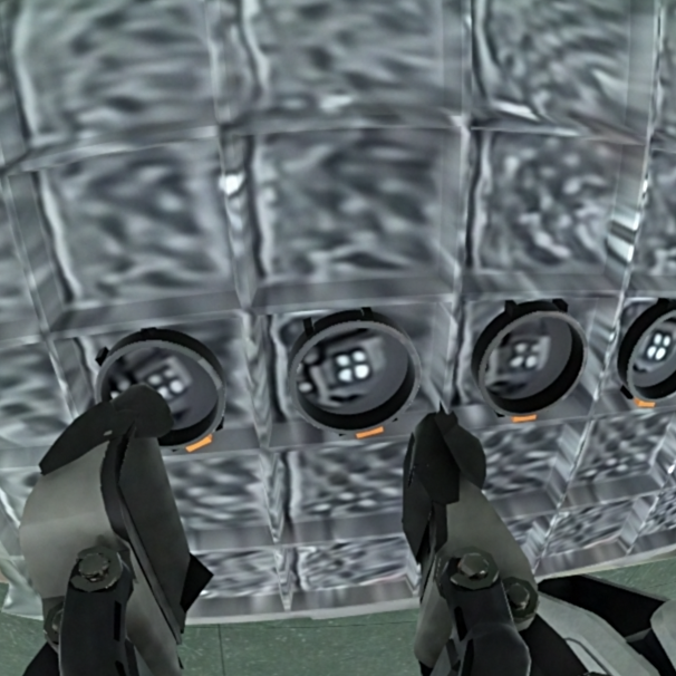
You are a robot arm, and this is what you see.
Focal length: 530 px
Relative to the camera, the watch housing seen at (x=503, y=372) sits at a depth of 20.0 centimetres.
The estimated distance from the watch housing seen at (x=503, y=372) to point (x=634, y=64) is 12.7 centimetres.
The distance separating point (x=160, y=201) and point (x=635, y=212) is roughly 16.1 centimetres.
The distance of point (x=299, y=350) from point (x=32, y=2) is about 14.3 centimetres.
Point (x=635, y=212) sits 16.5 centimetres from the camera.
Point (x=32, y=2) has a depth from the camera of 11.8 centimetres.
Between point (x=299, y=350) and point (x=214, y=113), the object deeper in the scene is point (x=299, y=350).
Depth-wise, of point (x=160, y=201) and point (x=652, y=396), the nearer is point (x=160, y=201).
